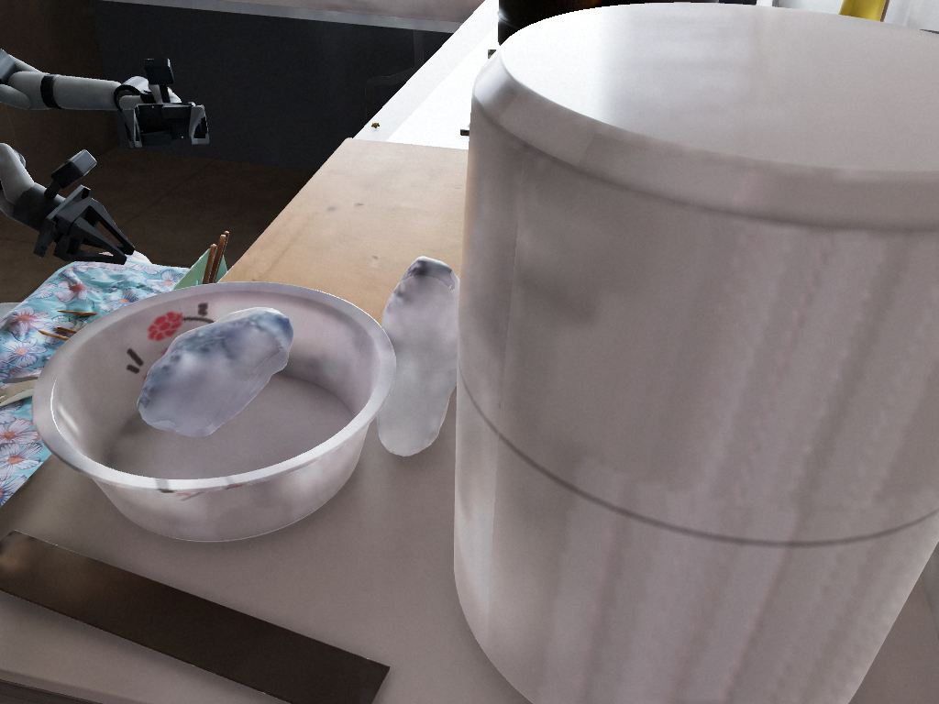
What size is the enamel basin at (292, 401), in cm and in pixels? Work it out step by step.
Physical size ≈ 21.3 cm
Edge pixels: (31, 411), (379, 411)
Size in pixels = 379 - 31 = 348 px
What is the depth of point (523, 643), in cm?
38.4
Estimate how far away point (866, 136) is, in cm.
24.5
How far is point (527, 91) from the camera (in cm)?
27.6
